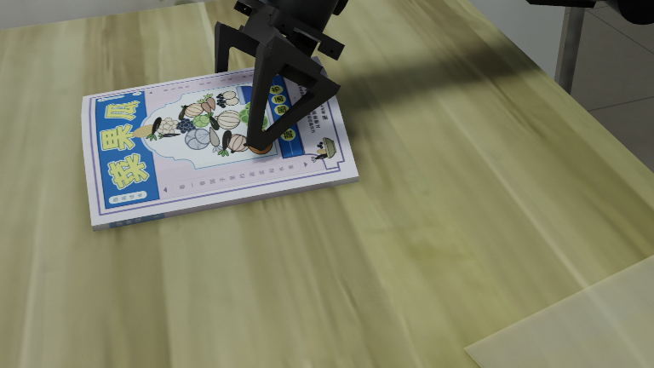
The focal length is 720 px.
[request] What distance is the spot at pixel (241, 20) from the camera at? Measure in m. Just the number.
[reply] 0.832
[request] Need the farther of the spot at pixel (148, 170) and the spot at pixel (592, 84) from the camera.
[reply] spot at pixel (592, 84)
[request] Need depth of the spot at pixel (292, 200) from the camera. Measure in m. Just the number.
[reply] 0.555
